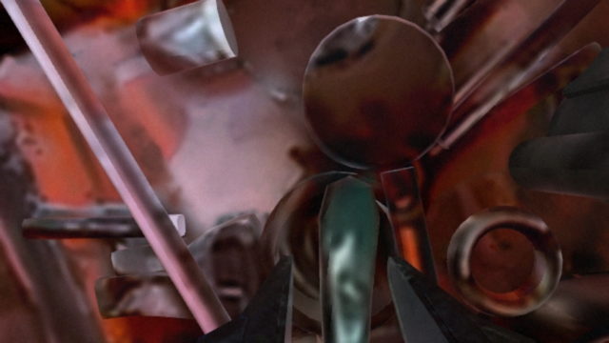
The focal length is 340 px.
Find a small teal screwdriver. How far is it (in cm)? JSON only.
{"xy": [359, 227], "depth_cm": 7.7}
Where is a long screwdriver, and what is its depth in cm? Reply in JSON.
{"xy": [117, 167], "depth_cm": 8.1}
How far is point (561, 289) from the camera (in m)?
0.110
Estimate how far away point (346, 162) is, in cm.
9.8
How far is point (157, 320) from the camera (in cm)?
12.0
